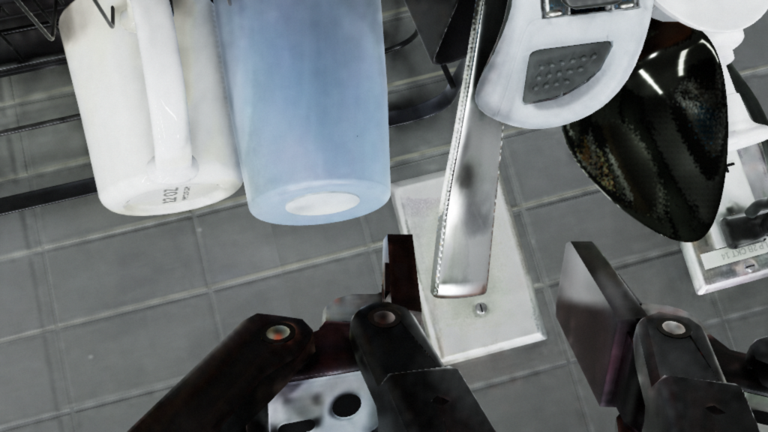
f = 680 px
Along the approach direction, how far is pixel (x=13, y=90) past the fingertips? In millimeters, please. 277mm
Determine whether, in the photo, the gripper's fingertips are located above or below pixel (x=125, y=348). above
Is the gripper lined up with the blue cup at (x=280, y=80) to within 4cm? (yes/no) no
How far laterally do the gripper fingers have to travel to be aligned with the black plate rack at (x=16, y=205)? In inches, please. 9.0in left
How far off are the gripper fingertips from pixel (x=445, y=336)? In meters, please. 0.239m
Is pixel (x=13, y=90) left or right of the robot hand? left
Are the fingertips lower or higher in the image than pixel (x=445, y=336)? higher
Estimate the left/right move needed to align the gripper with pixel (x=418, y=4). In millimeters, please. 12mm left
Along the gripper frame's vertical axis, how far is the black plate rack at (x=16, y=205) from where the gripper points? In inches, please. 2.5in down
